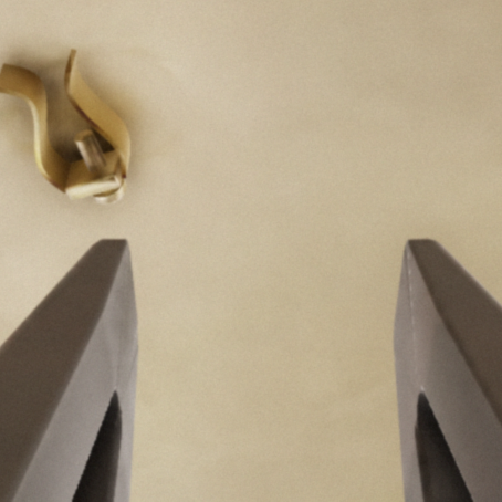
TCP proximity winner the spot at (166, 373) vs the spot at (461, 171): the spot at (461, 171)
the brass contact clip located at (82, 177) L/R of the fingertips: left
viewer distance to the brass contact clip located at (82, 177): 13.4 cm
